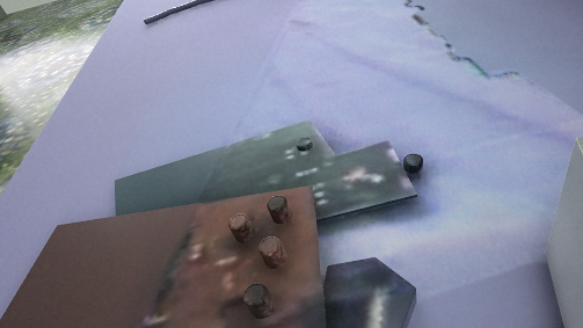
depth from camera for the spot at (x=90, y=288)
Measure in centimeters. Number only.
17.1
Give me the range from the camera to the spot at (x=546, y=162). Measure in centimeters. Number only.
17.4
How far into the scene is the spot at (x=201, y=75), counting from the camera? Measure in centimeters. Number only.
32.9
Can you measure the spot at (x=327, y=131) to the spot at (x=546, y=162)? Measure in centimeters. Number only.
10.8
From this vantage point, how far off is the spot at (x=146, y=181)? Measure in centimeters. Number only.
22.7
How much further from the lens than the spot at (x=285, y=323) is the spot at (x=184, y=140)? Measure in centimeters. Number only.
12.4
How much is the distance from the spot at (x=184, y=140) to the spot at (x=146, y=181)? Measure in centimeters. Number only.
4.1
